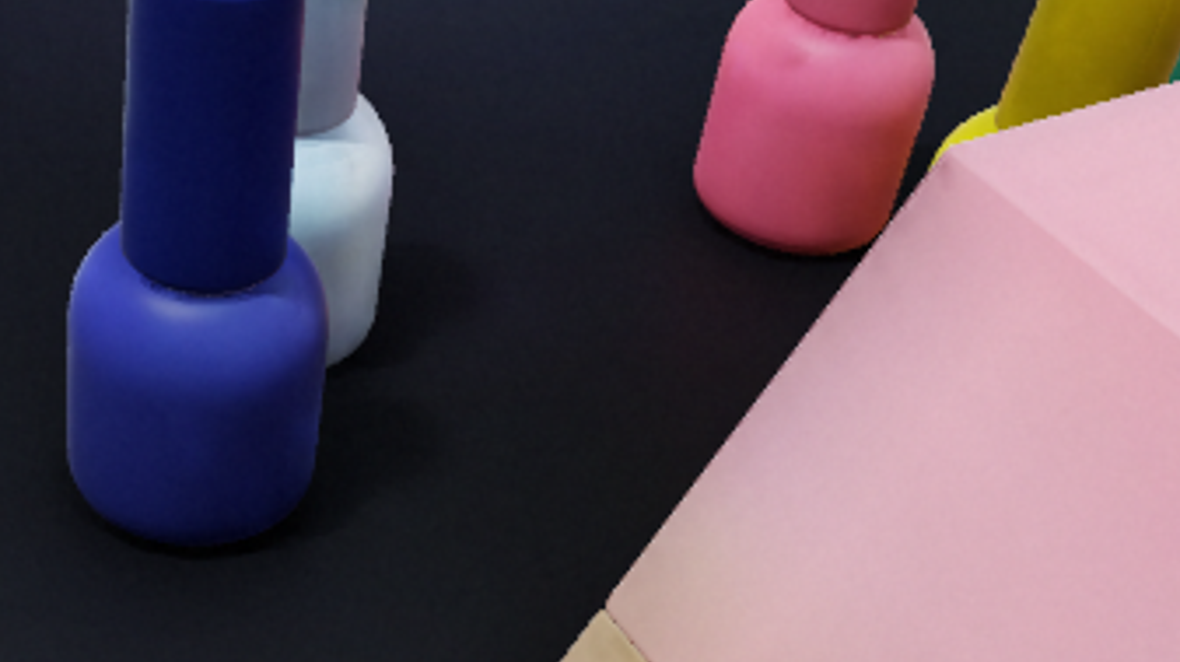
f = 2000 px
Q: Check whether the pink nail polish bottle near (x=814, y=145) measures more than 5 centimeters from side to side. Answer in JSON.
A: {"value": false}
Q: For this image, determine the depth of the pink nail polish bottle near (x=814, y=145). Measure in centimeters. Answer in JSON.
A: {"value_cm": 29.5}
